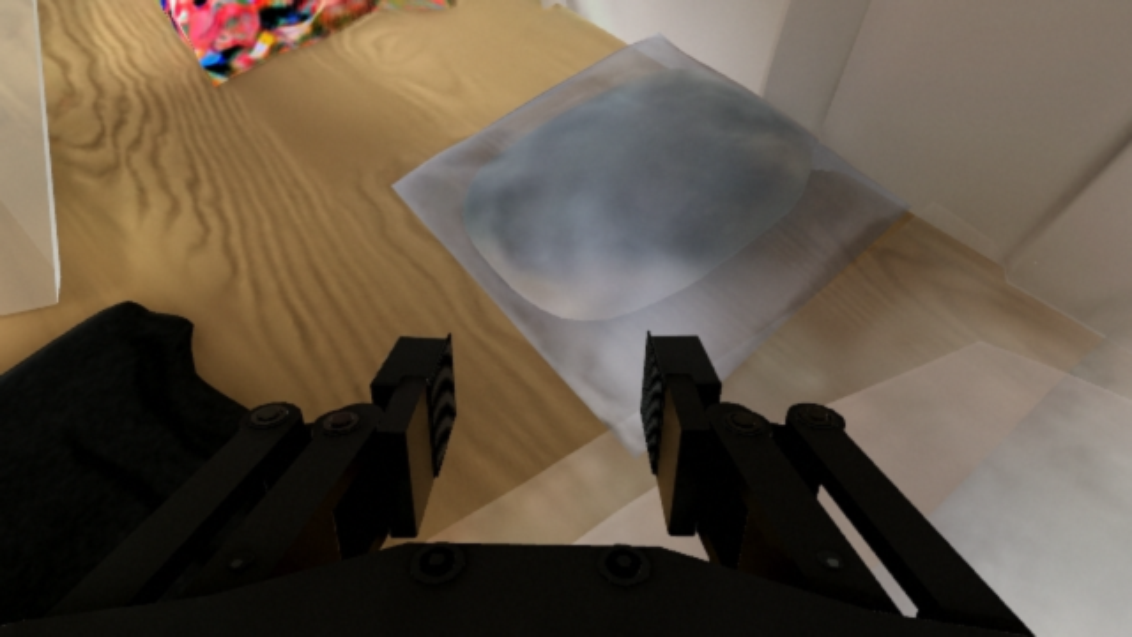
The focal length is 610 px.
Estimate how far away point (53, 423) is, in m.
0.29
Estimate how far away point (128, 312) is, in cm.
32.2
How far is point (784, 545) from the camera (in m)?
0.06
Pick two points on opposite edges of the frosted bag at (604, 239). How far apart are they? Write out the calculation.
Actual size ≈ 19.4 cm
Edges: (513, 323), (762, 97)
Size in the image = √((762 − 513)² + (323 − 97)²) = 336 px
